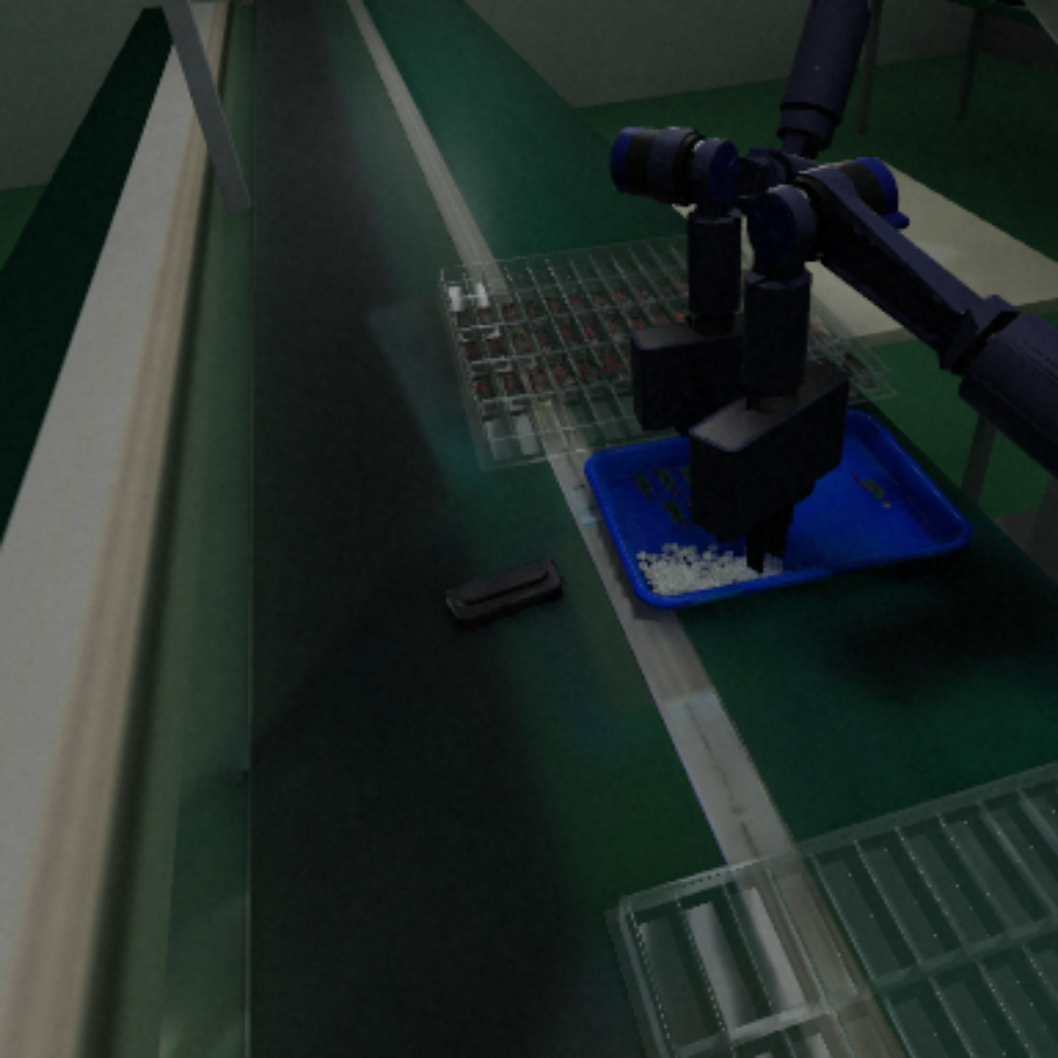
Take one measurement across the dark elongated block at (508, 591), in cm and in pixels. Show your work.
Real span ≈ 10.1 cm
Opposite edges: (452, 612), (555, 575)
Span in pixels = √((555 − 452)² + (612 − 575)²) = 109 px
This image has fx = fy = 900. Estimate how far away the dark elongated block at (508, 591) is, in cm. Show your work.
Distance = focal length × real span / span in pixels = 900 × 10.1 / 109 = 83.4 cm
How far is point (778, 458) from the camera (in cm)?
68.4
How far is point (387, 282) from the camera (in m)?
1.399
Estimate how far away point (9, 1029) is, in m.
0.555
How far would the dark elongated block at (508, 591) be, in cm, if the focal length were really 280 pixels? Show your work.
Distance = focal length × real span / span in pixels = 280 × 10.1 / 109 = 25.9 cm
